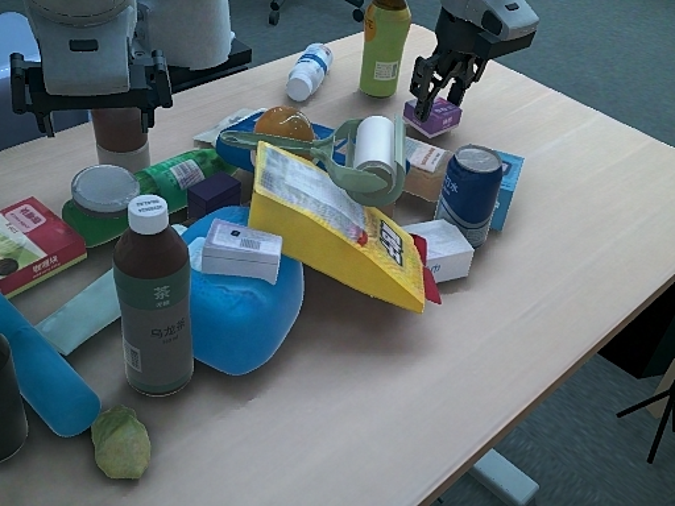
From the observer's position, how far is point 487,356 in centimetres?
78.9

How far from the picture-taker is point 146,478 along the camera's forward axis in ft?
2.101

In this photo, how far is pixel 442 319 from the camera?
82.4 centimetres

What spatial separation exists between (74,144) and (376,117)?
1.425 feet

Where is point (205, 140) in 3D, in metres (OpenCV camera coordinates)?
(-0.182, -0.154, 1.033)

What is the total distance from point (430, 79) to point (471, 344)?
0.396m

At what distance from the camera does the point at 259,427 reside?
0.692m

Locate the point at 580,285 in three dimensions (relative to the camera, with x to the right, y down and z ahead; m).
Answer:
(0.288, 0.038, 0.892)

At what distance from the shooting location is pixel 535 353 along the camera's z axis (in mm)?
799

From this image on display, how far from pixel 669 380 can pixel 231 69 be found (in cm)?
111.0

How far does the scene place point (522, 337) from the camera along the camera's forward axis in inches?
32.08

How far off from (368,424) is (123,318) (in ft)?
0.803

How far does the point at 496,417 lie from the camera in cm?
72.9

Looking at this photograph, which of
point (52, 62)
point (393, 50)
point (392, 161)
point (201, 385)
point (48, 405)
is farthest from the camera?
point (393, 50)

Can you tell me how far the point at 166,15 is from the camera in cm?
112.0

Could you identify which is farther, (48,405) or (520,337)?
(520,337)
